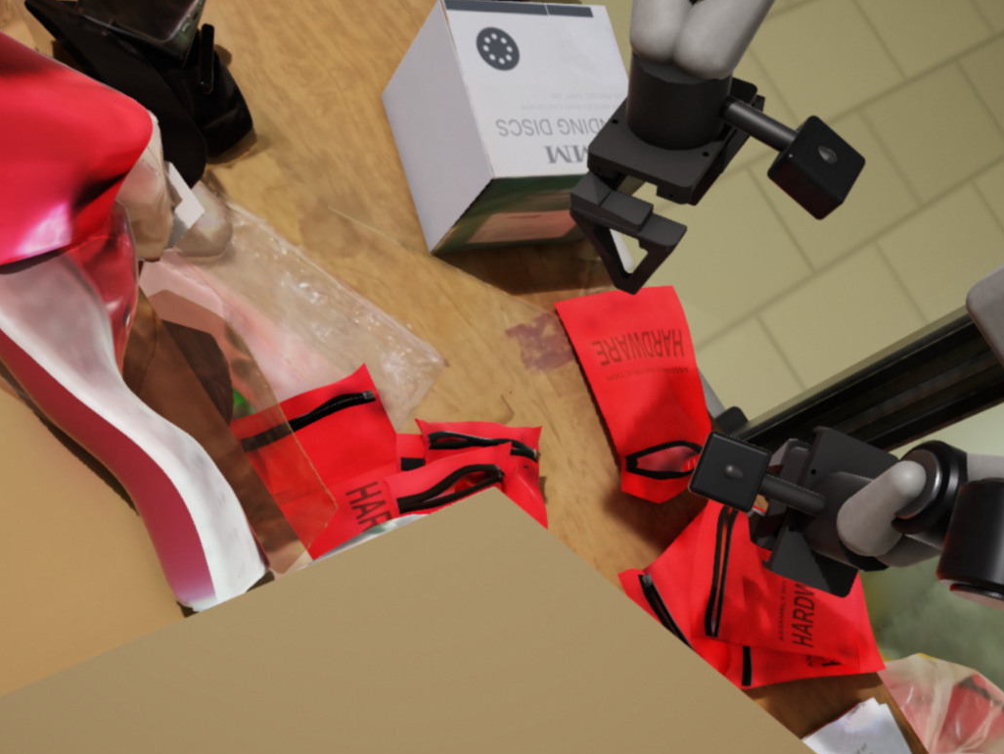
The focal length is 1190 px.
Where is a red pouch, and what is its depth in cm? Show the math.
Pixel: (664, 406)
Edge pixels: (612, 290), (684, 489)
Size in pixels = √((684 - 612)² + (489 - 290)²) = 212 px
Physical size ≈ 18.8 cm
Depth = focal length · physical size / size in pixels = 1190 · 18.8 / 212 = 105.5 cm
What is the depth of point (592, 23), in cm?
98.1
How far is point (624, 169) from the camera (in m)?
0.667
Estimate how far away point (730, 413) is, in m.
1.691
